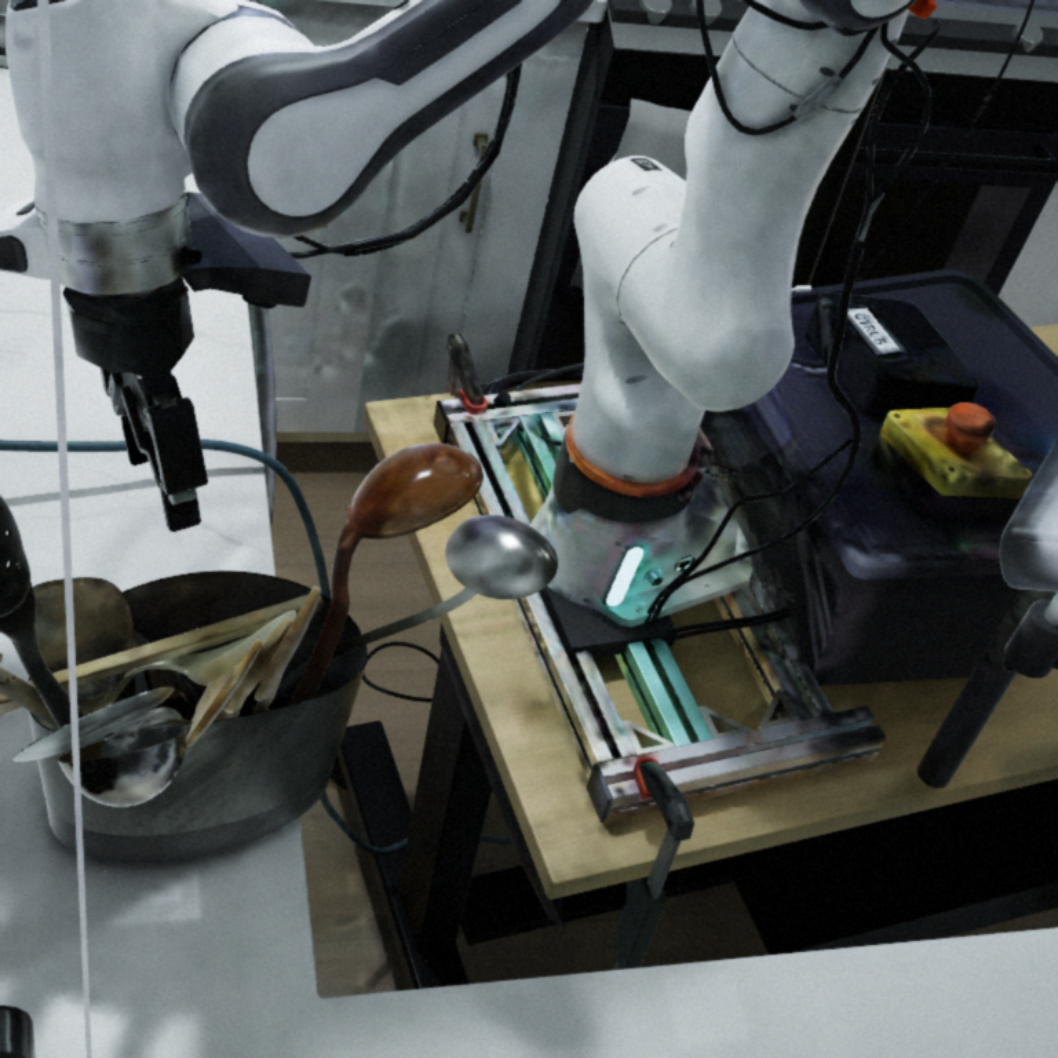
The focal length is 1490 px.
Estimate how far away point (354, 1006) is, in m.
0.934
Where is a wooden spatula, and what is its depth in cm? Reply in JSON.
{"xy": [223, 630], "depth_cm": 92.0}
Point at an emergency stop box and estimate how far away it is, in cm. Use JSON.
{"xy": [922, 451], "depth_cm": 131.2}
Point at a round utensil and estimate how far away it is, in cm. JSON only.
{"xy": [130, 777], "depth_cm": 74.6}
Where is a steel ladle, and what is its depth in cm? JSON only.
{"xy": [486, 550], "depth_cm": 87.0}
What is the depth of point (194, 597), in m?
0.962
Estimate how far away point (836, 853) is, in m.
1.910
